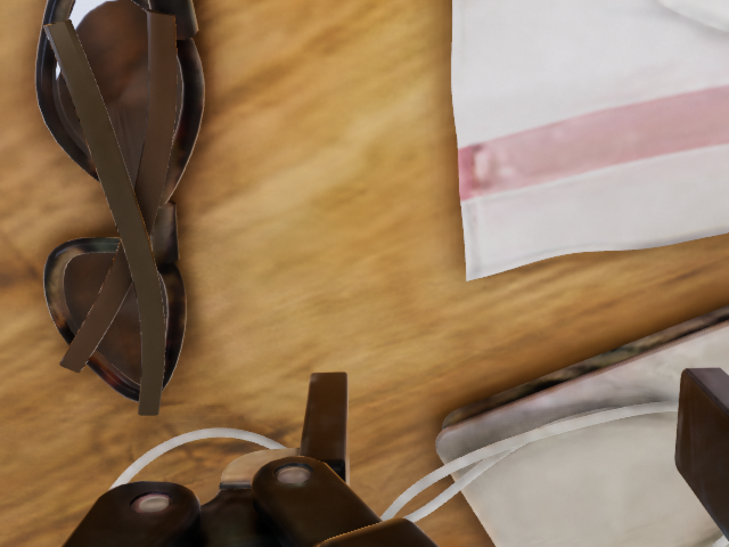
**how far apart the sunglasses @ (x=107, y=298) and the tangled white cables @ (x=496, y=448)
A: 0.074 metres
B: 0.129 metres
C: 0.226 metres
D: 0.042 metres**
B

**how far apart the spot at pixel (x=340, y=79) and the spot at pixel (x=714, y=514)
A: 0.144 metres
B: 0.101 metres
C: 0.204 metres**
A

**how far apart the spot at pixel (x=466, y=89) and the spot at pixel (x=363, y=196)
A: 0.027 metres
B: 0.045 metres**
B

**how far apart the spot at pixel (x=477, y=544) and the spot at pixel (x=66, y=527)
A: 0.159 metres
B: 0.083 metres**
A

